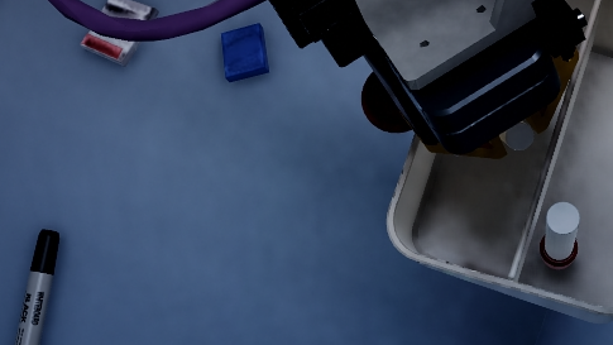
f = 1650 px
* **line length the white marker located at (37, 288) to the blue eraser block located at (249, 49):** 22.0 centimetres.
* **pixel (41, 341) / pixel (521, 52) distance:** 71.4 centimetres.
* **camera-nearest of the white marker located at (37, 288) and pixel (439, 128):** Pixel (439, 128).
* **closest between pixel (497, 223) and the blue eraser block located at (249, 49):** Pixel (497, 223).
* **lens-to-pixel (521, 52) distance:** 49.0 centimetres.
